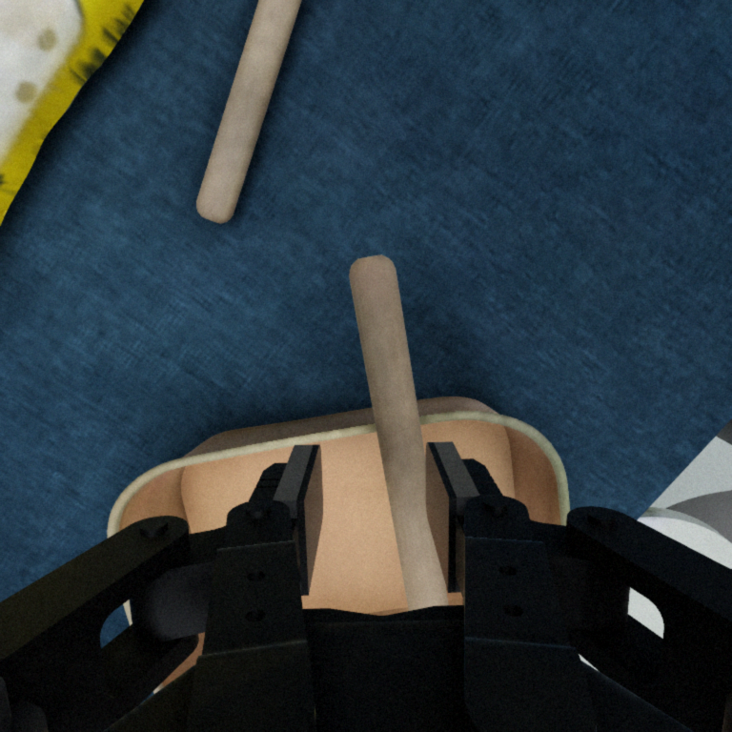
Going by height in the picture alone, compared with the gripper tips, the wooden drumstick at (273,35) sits higher.
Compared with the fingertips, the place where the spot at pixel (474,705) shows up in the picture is lower.
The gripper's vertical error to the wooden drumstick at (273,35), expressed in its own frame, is 13.7 cm up.
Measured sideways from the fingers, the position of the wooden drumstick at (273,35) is 3.6 cm to the left.
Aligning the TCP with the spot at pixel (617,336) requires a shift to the right.
